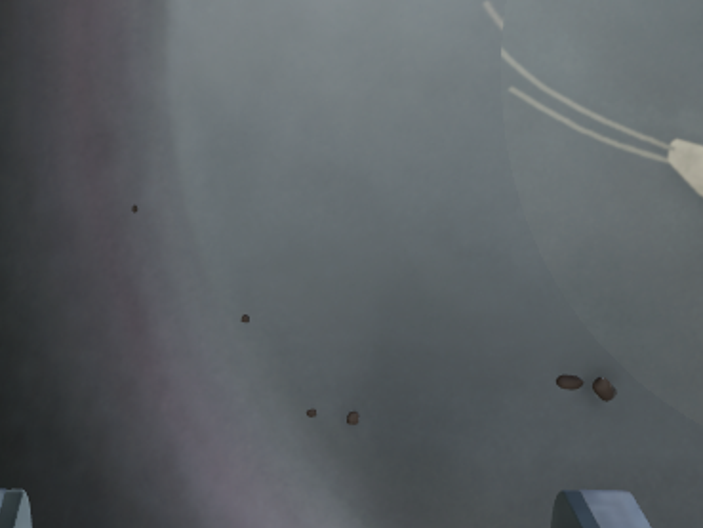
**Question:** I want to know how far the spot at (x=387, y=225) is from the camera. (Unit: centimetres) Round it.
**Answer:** roughly 23 centimetres

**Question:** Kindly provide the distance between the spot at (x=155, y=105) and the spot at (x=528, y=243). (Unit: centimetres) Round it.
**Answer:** roughly 6 centimetres

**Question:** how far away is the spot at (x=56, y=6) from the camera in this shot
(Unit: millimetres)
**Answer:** roughly 208 millimetres

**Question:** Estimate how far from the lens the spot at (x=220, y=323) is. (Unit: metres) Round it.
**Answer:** roughly 0.23 metres

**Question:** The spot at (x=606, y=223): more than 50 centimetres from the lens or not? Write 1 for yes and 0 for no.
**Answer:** 0

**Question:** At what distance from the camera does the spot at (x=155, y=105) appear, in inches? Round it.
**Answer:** roughly 9 inches

